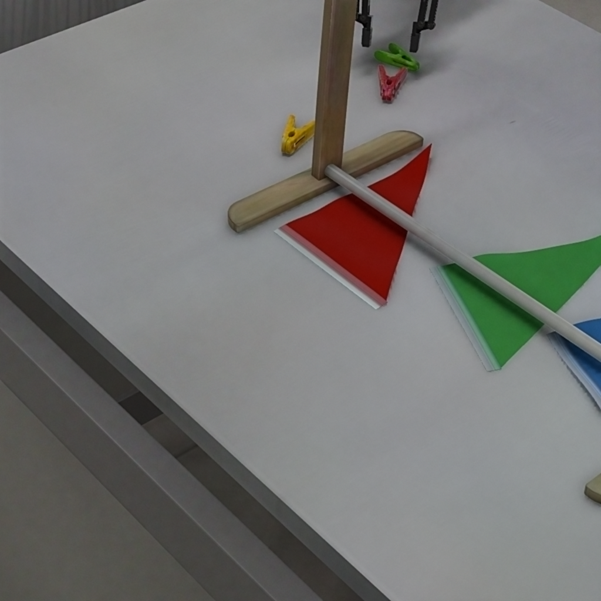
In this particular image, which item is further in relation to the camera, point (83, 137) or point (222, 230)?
point (83, 137)

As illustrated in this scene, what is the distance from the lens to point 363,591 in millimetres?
1020

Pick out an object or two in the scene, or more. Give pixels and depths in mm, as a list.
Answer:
- yellow clip (293, 139): 1383 mm
- green clip (398, 54): 1513 mm
- wooden stand (331, 94): 1286 mm
- red triangle flag (350, 237): 1295 mm
- red clip (386, 86): 1457 mm

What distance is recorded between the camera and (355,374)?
116.3cm

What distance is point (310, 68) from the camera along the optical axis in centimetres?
151.0

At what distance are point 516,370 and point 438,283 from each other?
11.9 centimetres

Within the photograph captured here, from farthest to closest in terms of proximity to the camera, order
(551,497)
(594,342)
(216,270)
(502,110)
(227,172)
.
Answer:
(502,110) → (227,172) → (216,270) → (594,342) → (551,497)

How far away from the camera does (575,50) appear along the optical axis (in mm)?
1551

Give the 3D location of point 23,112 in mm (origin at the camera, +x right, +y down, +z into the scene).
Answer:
(-272, -185, 1433)

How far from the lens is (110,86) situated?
1473mm

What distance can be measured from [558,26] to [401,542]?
757mm

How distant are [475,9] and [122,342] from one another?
25.70 inches

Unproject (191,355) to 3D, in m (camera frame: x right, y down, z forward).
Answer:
(-0.088, 0.044, 1.174)

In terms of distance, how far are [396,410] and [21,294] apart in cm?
81.7

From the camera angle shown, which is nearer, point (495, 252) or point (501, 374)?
point (501, 374)

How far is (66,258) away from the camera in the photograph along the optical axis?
1.263m

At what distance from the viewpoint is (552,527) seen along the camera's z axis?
3.435ft

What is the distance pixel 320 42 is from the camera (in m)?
1.549
